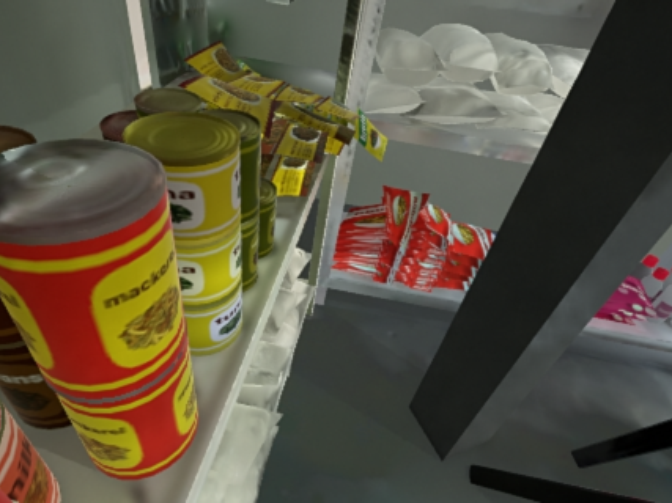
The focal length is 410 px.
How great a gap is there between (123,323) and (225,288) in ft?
0.49

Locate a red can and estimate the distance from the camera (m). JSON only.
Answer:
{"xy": [115, 434], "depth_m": 0.246}

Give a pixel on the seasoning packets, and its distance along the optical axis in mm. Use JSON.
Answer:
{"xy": [290, 129], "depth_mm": 599}

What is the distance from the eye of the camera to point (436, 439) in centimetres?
93.6

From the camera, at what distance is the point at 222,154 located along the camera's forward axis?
0.26m

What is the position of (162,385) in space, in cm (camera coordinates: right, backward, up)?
(-10.5, -24.2, -8.2)

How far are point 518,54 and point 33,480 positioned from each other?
974 mm

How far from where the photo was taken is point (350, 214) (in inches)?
42.90

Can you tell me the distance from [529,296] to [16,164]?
642 millimetres

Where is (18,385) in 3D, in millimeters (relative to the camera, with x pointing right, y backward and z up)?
(-218, -269, -92)

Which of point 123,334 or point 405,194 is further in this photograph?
point 405,194

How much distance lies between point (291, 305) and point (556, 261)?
549 millimetres

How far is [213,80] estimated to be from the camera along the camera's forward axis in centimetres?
58.3

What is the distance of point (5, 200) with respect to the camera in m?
0.16

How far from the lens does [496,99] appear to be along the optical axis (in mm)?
919

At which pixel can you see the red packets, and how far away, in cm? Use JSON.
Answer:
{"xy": [373, 247], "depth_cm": 110.9}

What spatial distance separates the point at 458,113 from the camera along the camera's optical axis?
85.2cm

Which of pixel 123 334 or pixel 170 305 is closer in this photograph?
pixel 123 334

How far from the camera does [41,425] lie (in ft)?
0.99

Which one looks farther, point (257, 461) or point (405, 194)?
point (405, 194)
